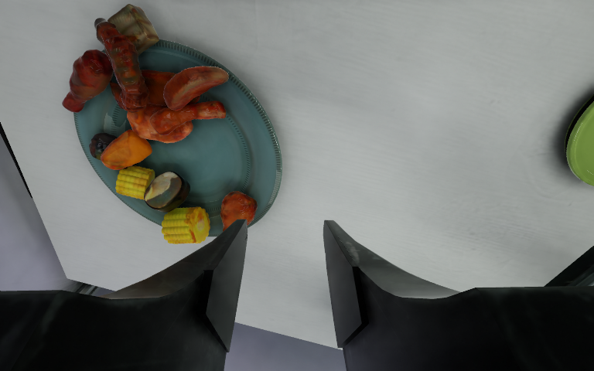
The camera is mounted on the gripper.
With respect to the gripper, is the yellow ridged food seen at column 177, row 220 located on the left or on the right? left
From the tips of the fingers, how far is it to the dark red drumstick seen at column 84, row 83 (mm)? 228 millimetres
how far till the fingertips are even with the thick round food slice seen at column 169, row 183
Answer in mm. 115 millimetres
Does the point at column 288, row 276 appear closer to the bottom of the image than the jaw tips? yes
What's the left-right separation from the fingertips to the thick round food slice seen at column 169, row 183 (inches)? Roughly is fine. left: 5 inches
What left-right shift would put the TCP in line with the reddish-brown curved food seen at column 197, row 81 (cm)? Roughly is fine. left: 7 centimetres
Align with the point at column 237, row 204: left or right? left
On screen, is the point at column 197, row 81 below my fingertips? no
